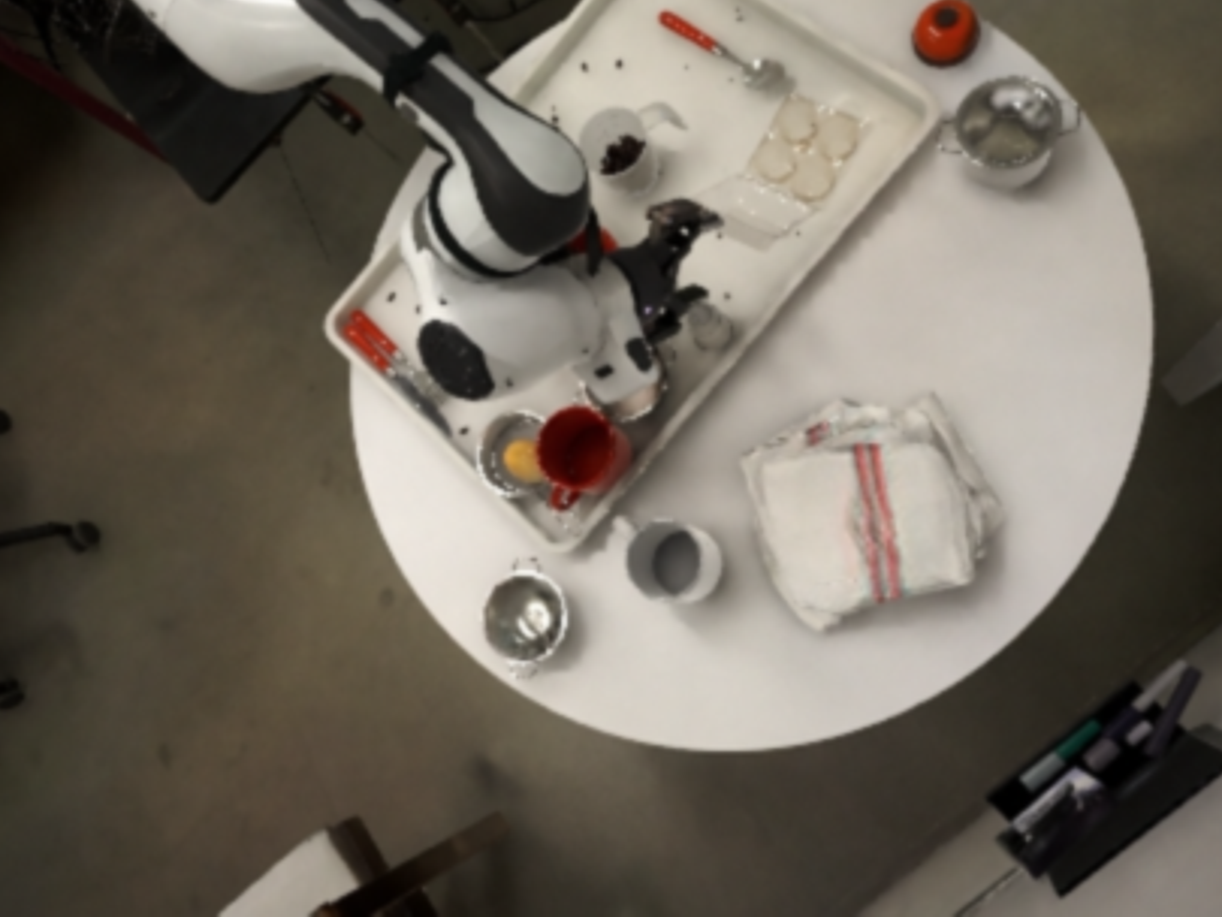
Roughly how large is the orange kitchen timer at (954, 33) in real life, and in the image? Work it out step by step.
Physical span: about 7.1 cm
Edges: (911, 33), (980, 33)
Apparent span = 980 - 911 = 69 px
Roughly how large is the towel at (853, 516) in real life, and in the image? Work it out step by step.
Physical span: about 20.7 cm
Edges: (772, 535), (981, 488)
Apparent span = sqrt((981 - 772)^2 + (535 - 488)^2) = 214 px
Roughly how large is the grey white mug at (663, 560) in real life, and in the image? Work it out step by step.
Physical span: about 10.0 cm
Edges: (625, 558), (720, 564)
Apparent span = sqrt((720 - 625)^2 + (564 - 558)^2) = 95 px
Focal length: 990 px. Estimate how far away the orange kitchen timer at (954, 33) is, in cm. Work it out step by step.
Distance from the camera = focal length * physical span / apparent span = 990 * 7.1 / 69 = 101.9 cm
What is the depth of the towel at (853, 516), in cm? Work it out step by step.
Distance from the camera = focal length * physical span / apparent span = 990 * 20.7 / 214 = 95.8 cm
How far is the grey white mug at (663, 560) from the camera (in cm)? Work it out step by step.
Distance from the camera = focal length * physical span / apparent span = 990 * 10.0 / 95 = 104.2 cm
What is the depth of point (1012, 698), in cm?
160.6
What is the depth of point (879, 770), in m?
1.65
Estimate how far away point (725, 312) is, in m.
1.11
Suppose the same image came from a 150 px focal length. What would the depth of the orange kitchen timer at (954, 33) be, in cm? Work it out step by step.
Distance from the camera = focal length * physical span / apparent span = 150 * 7.1 / 69 = 15.4 cm
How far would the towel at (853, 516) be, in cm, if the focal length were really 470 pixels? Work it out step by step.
Distance from the camera = focal length * physical span / apparent span = 470 * 20.7 / 214 = 45.5 cm
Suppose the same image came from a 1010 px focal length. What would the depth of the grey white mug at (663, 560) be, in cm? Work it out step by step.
Distance from the camera = focal length * physical span / apparent span = 1010 * 10.0 / 95 = 106.3 cm
